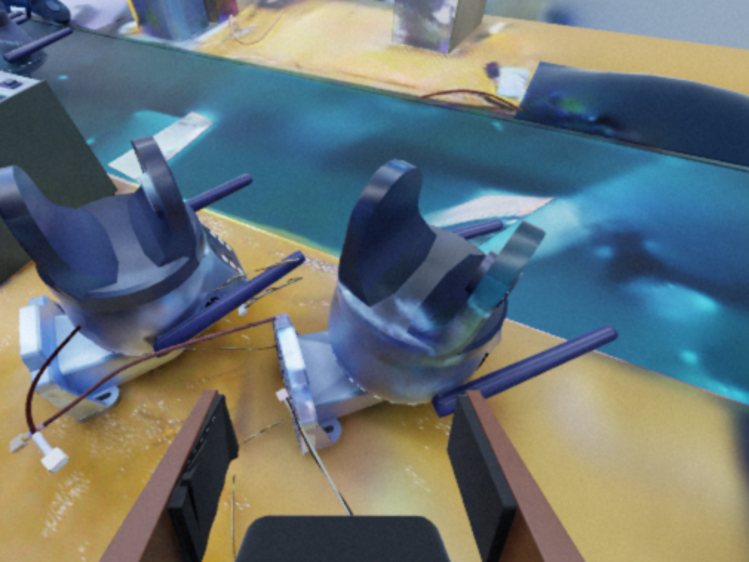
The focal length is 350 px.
nearest to tool tip (the spot at pixel column 473, row 550 vs the spot at pixel column 365, row 281)	the spot at pixel column 365, row 281
offset from gripper axis to the spot at pixel column 374, row 513	2.4 centimeters to the right; 16.6 centimeters down
the spot at pixel column 374, row 513 forward separation from fingertips along the approach axis	7.3 centimeters
